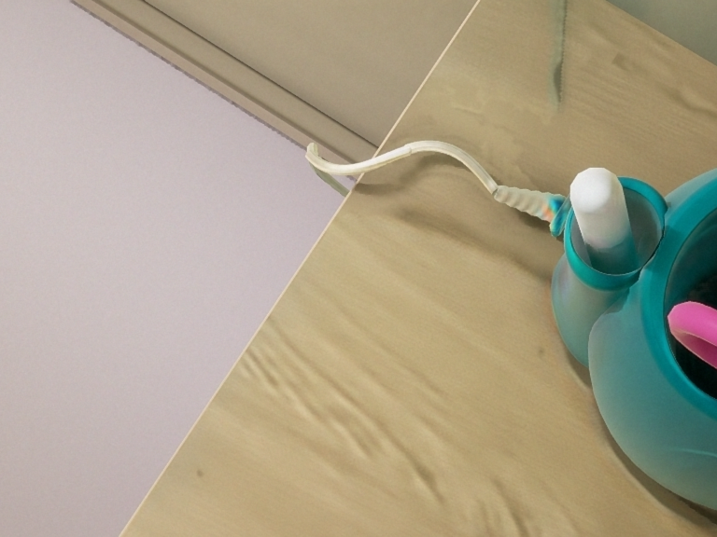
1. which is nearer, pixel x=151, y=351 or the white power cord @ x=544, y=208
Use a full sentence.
Comparing how far pixel x=151, y=351 and the white power cord @ x=544, y=208 are from the camera, the nearer is the white power cord @ x=544, y=208.
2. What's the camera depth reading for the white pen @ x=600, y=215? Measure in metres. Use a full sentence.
Measured from the camera, the white pen @ x=600, y=215 is 0.47 meters away.
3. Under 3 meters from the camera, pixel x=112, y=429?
Yes.
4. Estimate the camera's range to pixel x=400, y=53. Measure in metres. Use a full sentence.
Relative to the camera, pixel x=400, y=53 sits at a depth of 0.92 meters.
